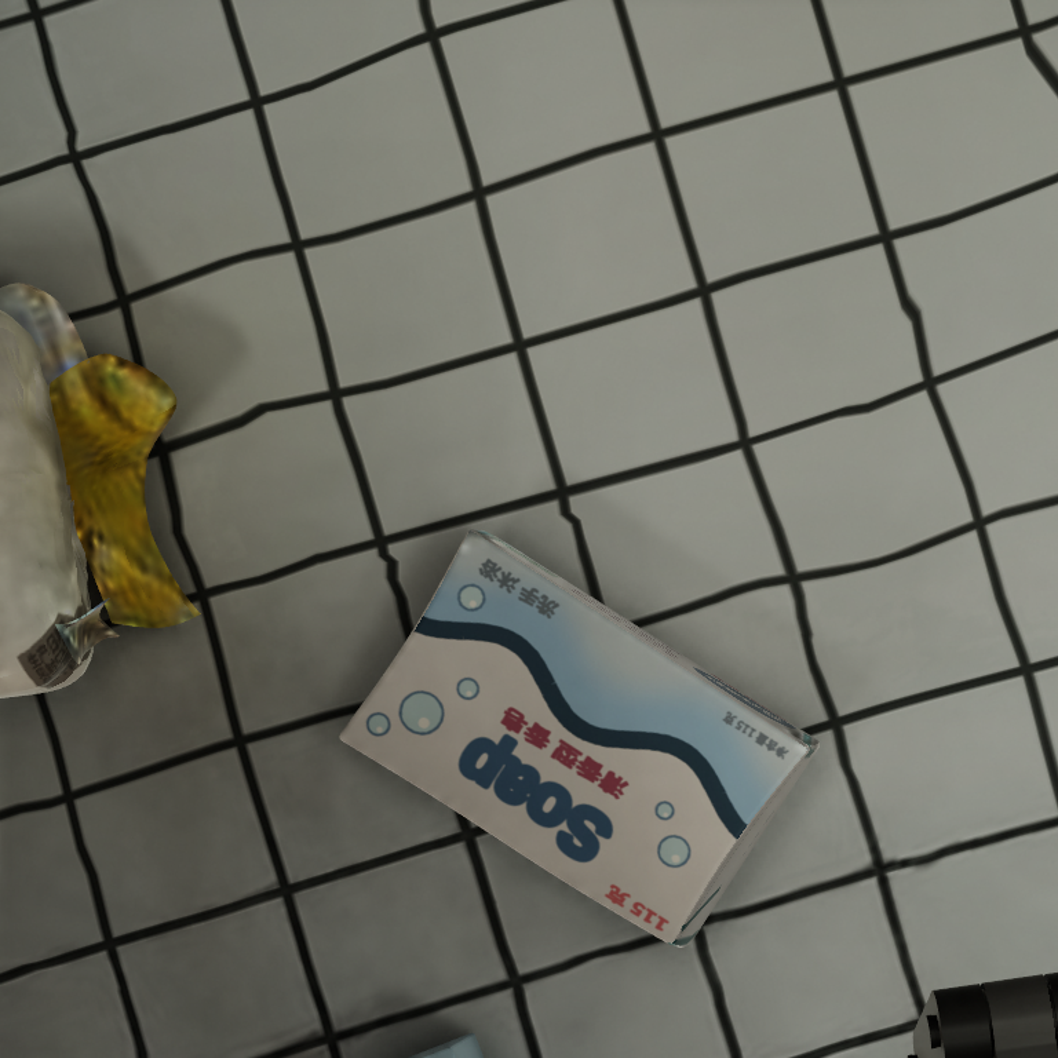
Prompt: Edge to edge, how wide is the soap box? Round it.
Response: 6 cm

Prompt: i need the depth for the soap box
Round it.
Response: 98 cm

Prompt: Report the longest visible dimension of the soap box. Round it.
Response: 10 cm

